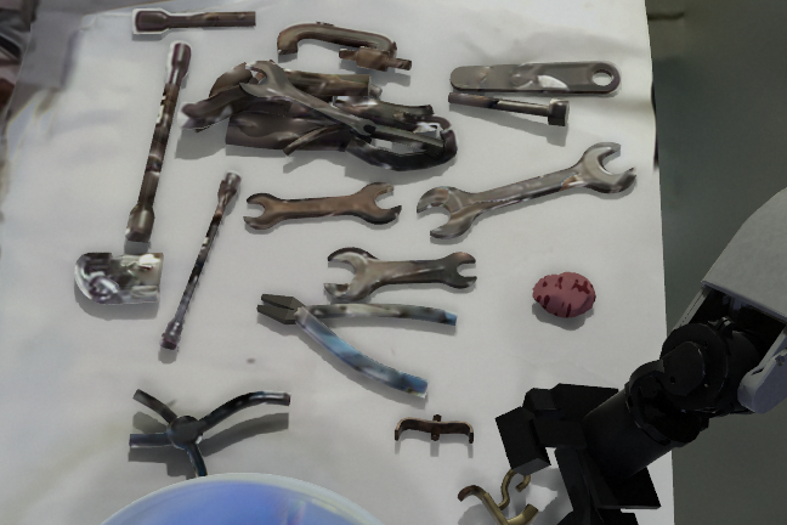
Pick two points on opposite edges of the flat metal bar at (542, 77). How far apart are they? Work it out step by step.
Real size: about 16.1 cm
Opposite edges: (450, 77), (621, 77)
Size in pixels = 621 - 450 = 171 px
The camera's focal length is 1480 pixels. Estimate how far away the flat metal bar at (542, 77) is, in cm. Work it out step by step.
Distance = focal length * real size / size in pixels = 1480 * 16.1 / 171 = 139.3 cm
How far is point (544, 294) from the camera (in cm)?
128.6
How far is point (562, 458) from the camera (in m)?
1.134
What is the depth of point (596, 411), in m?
1.124
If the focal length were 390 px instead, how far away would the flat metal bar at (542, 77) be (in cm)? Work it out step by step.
Distance = focal length * real size / size in pixels = 390 * 16.1 / 171 = 36.7 cm
